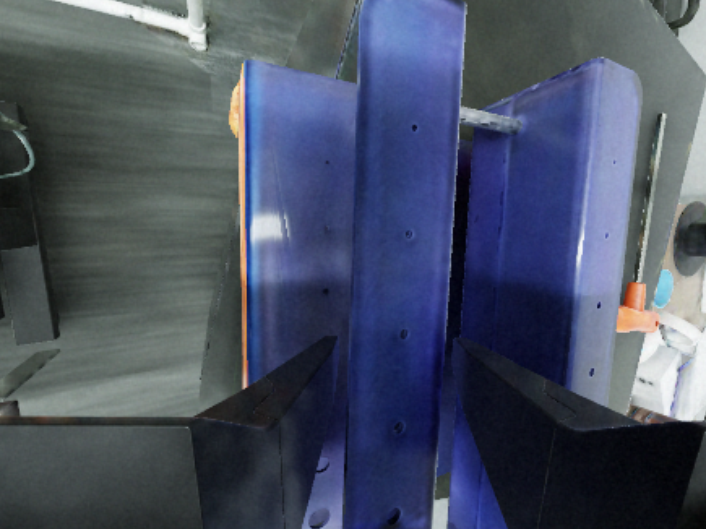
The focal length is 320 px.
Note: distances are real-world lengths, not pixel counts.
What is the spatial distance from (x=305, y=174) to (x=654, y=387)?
3.086 feet

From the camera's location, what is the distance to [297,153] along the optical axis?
0.103 meters

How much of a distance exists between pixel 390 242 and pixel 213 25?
1.196m

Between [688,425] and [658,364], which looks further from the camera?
[658,364]

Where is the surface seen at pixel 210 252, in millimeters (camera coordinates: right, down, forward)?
(-426, -40, 1027)

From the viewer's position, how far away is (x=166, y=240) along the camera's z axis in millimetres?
983

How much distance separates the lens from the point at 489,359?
0.269 feet

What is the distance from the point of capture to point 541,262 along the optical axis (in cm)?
9.7

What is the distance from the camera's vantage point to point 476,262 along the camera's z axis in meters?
0.124

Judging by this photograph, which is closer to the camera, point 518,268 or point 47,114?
point 518,268

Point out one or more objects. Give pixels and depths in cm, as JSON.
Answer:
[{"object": "white plastic bag", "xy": [698, 387], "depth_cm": 67.4}]

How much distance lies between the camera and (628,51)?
0.683 ft

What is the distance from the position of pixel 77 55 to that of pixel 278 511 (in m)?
1.192

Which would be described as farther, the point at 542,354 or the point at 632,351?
the point at 632,351

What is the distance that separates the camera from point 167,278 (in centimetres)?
99.7

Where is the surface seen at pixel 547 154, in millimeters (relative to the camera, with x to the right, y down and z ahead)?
(62, -34, 94)

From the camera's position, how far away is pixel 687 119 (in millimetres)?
248

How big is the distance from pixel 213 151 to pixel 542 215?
1.065 metres
